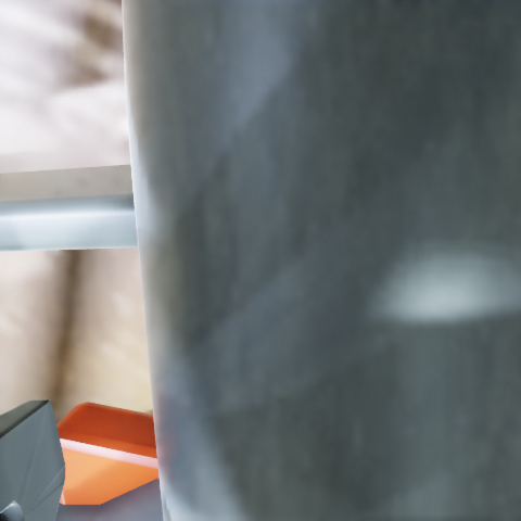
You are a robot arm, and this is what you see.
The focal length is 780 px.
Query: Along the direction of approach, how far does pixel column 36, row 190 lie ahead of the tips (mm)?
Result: 20 millimeters
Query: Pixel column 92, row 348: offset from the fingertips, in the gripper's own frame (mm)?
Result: Left 58 millimeters; down 22 millimeters; forward 52 millimeters
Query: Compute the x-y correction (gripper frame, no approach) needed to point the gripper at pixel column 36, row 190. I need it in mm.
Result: Left 49 millimeters; up 29 millimeters
